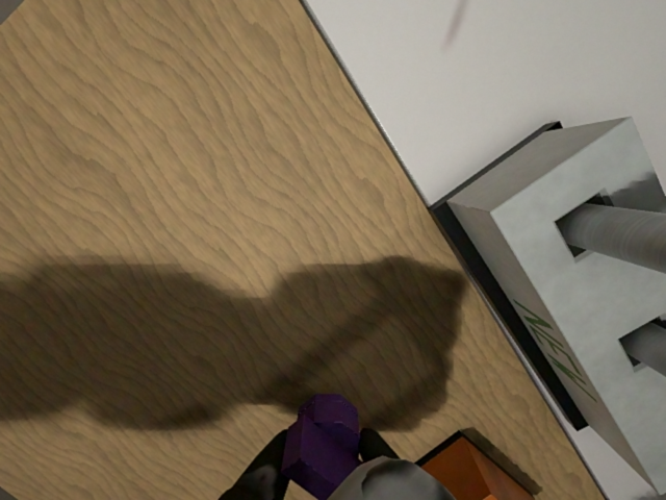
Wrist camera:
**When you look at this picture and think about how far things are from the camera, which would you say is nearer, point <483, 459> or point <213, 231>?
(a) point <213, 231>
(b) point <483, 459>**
a

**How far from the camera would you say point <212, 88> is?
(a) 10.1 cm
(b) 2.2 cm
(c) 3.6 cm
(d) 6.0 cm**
a

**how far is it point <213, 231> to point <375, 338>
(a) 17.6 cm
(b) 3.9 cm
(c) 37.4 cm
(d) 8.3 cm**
d

